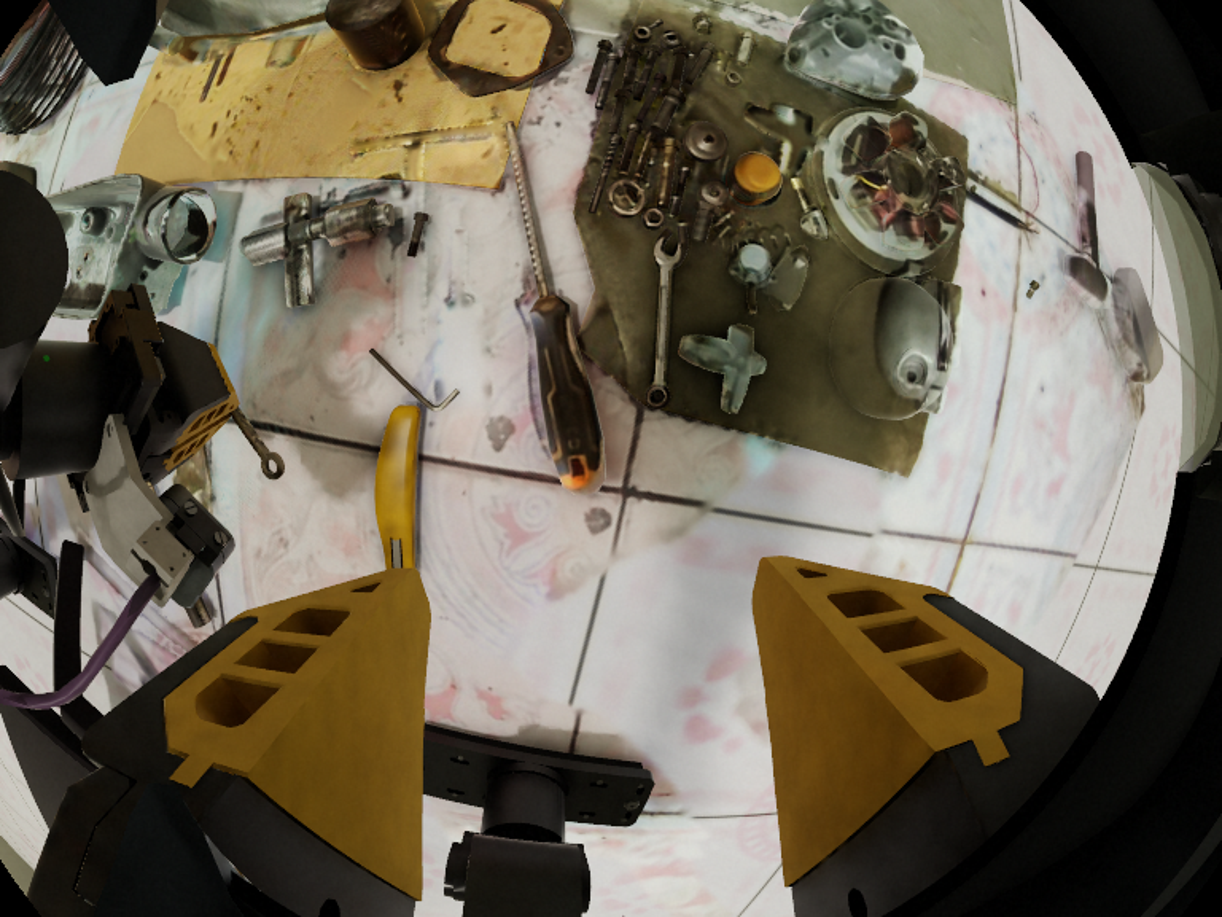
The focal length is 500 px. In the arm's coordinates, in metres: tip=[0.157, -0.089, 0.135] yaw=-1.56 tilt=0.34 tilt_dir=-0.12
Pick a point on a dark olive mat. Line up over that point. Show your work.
Dark olive mat: at (629, 274)
Where the gripper would land: (575, 436)
Gap right in the picture ~ 0.035 m
Gap up in the picture ~ 0.091 m
Picture right, in the arm's axes = (cos(yaw), sin(yaw)) = (cos(-1.56), sin(-1.56)) = (0.011, -1.000)
Picture up, in the arm's axes = (-sin(yaw), cos(yaw)) = (1.000, 0.011)
Move = gap right * picture right + gap up * picture up = 0.035 * (0.011, -1.000) + 0.091 * (1.000, 0.011) = (0.091, -0.034) m
Goal = tip + move = (0.157, -0.089) + (0.091, -0.034) = (0.248, -0.123) m
Distance to move = sqrt(0.091**2 + (-0.034)**2) = 0.097 m
Lined up before moving (within 0.02 m)? 0.097 >= 0.02, so no
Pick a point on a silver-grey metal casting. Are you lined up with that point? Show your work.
Silver-grey metal casting: at (825, 37)
Where the gripper would land: (575, 436)
Gap right in the picture ~ 0.162 m
Gap up in the picture ~ 0.257 m
Picture right, in the arm's axes = (cos(yaw), sin(yaw)) = (cos(-1.56), sin(-1.56)) = (0.011, -1.000)
Picture up, in the arm's axes = (-sin(yaw), cos(yaw)) = (1.000, 0.011)
Move = gap right * picture right + gap up * picture up = 0.162 * (0.011, -1.000) + 0.257 * (1.000, 0.011) = (0.259, -0.159) m
Goal = tip + move = (0.157, -0.089) + (0.259, -0.159) = (0.416, -0.248) m
Distance to move = sqrt(0.259**2 + (-0.159)**2) = 0.304 m
Lined up (within 0.02 m)? 0.304 >= 0.02, so no
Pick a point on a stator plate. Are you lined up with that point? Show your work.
Stator plate: at (880, 158)
Where the gripper would land: (575, 436)
Gap right in the picture ~ 0.206 m
Gap up in the picture ~ 0.182 m
Picture right, in the arm's axes = (cos(yaw), sin(yaw)) = (cos(-1.56), sin(-1.56)) = (0.011, -1.000)
Picture up, in the arm's axes = (-sin(yaw), cos(yaw)) = (1.000, 0.011)
Move = gap right * picture right + gap up * picture up = 0.206 * (0.011, -1.000) + 0.182 * (1.000, 0.011) = (0.184, -0.204) m
Goal = tip + move = (0.157, -0.089) + (0.184, -0.204) = (0.341, -0.293) m
Distance to move = sqrt(0.184**2 + (-0.204)**2) = 0.275 m
Lined up (within 0.02 m)? 0.275 >= 0.02, so no
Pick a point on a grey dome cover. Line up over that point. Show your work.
Grey dome cover: at (898, 360)
Where the gripper would land: (575, 436)
Gap right in the picture ~ 0.191 m
Gap up in the picture ~ 0.042 m
Picture right, in the arm's axes = (cos(yaw), sin(yaw)) = (cos(-1.56), sin(-1.56)) = (0.011, -1.000)
Picture up, in the arm's axes = (-sin(yaw), cos(yaw)) = (1.000, 0.011)
Move = gap right * picture right + gap up * picture up = 0.191 * (0.011, -1.000) + 0.042 * (1.000, 0.011) = (0.044, -0.191) m
Goal = tip + move = (0.157, -0.089) + (0.044, -0.191) = (0.201, -0.280) m
Distance to move = sqrt(0.044**2 + (-0.191)**2) = 0.196 m
Lined up before moving (within 0.02 m)? 0.196 >= 0.02, so no
